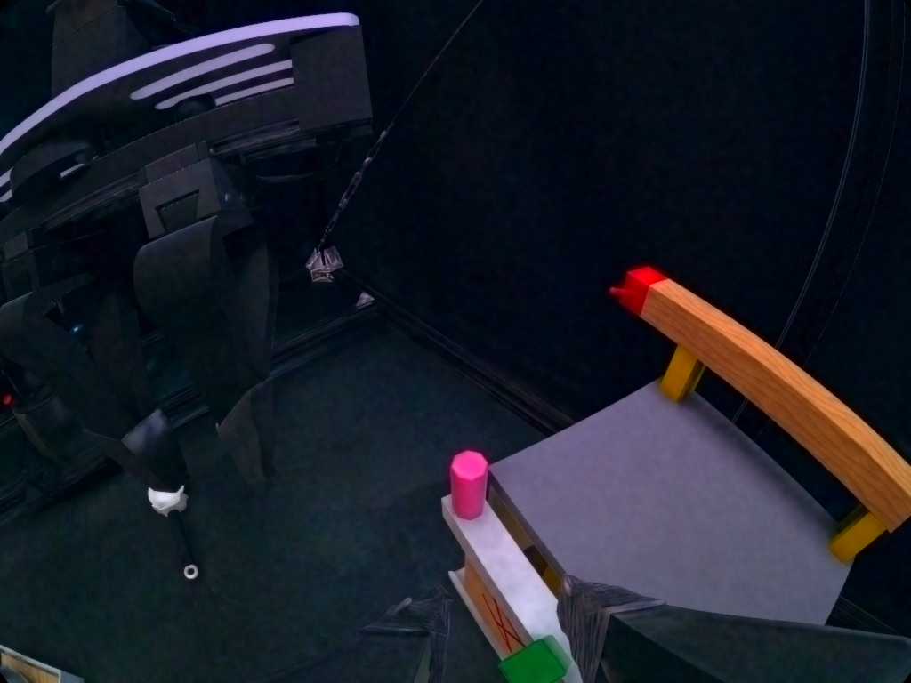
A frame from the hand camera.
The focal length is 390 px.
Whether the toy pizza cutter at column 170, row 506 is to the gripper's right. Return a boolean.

false

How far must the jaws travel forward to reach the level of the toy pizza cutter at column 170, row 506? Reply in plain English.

Something like 167 mm.

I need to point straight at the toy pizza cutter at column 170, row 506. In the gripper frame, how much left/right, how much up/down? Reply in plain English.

Shift 259 mm left and 85 mm down.

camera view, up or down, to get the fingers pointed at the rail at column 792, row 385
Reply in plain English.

Needs to go up.

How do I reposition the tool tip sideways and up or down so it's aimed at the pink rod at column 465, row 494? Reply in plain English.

Adjust 9 mm left and 8 mm up.

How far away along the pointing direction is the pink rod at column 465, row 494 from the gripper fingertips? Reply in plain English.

45 mm.

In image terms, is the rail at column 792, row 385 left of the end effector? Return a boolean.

false

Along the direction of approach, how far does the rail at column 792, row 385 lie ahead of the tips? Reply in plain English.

Roughly 35 mm ahead of the tips.

